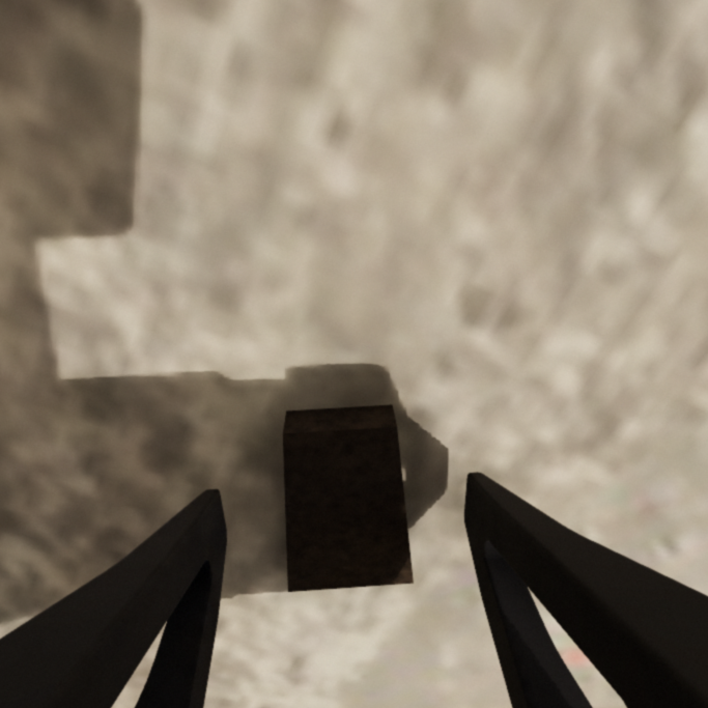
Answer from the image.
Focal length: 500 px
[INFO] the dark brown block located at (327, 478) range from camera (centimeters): 11.3
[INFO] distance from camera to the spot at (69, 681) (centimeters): 5.2
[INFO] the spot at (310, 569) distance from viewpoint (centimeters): 13.1
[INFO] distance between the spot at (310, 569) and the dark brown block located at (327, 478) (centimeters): 3.4
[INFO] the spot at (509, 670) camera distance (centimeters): 9.2
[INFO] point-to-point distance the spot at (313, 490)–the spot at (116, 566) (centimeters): 4.8
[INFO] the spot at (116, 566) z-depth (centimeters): 7.5
